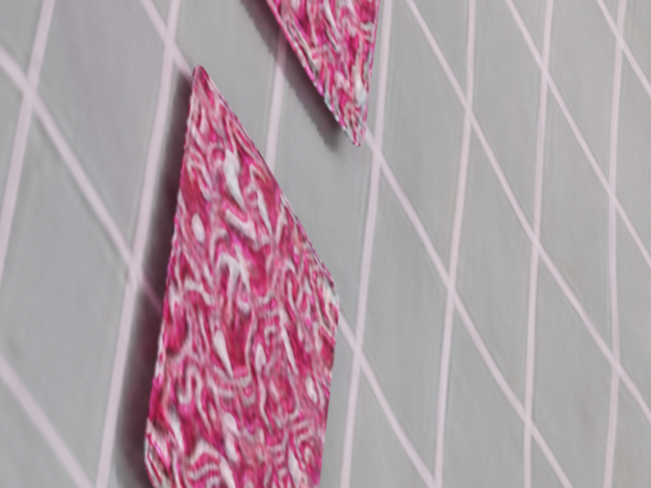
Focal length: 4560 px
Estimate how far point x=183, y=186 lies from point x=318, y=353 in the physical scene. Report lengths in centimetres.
Approx. 5.1cm

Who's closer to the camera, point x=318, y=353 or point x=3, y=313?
Point x=3, y=313

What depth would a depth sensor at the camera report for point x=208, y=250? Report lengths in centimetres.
Approx. 70.3cm

